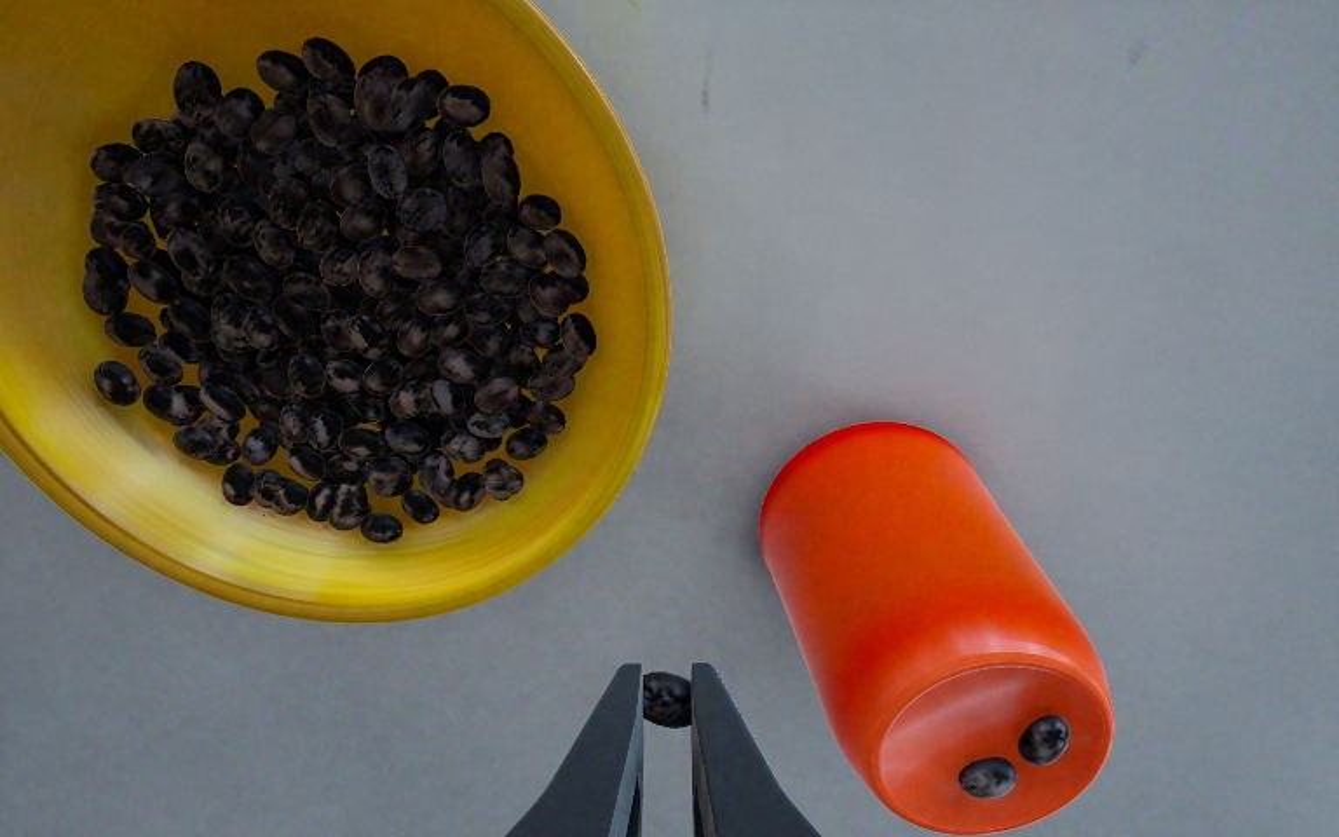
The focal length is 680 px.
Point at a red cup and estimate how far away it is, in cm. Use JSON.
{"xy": [869, 527], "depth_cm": 16.1}
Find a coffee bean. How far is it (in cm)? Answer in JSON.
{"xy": [661, 686], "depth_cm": 10.2}
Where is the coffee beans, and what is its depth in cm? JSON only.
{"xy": [279, 253], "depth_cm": 15.3}
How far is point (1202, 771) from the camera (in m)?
0.256
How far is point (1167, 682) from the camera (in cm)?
23.9
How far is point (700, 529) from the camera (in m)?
0.215
